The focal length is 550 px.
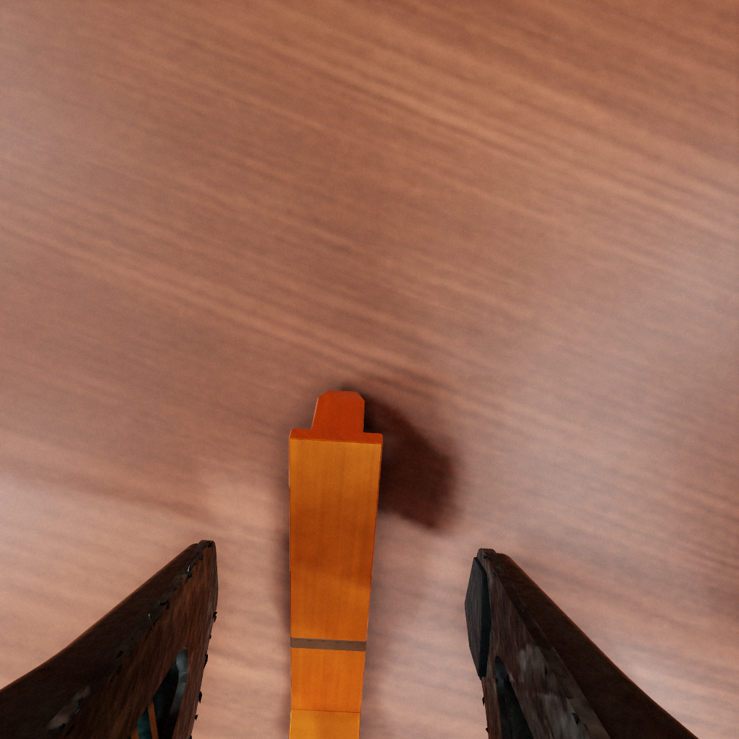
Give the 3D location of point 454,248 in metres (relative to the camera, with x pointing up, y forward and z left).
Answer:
(0.021, 0.096, -0.015)

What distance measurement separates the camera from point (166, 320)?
9.8cm

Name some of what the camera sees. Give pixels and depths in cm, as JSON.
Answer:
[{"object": "orange strip", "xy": [322, 629], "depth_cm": 10.0}]

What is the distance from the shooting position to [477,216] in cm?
9.5

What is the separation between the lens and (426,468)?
0.10 meters

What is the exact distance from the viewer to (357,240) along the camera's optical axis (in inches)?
3.76

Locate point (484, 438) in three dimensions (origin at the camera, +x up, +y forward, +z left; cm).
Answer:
(-1.3, 10.3, -2.1)

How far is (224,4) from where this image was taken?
0.289 ft

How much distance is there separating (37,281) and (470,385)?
0.08m

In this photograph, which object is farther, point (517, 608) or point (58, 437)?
point (58, 437)

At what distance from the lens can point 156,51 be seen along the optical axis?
89 mm

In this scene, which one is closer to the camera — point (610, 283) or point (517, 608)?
point (517, 608)

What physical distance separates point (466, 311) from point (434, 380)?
0.045 ft

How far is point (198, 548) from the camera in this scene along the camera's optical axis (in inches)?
3.37

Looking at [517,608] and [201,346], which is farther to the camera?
[201,346]

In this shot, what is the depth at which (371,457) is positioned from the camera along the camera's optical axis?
0.08m

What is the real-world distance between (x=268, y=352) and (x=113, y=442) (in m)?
0.03
